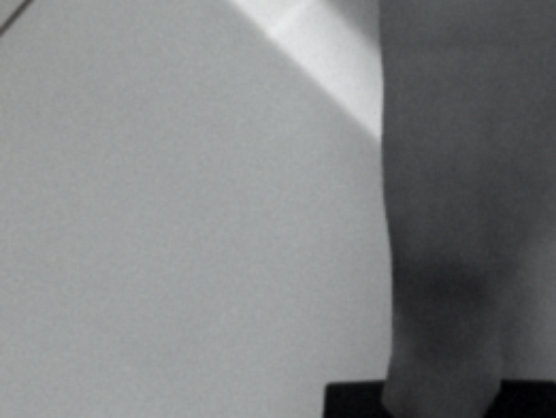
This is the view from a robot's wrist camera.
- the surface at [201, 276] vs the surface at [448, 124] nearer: The surface at [448, 124].
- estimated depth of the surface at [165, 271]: 18 cm.
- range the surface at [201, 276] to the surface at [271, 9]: 3 cm.
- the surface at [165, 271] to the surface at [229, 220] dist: 1 cm.
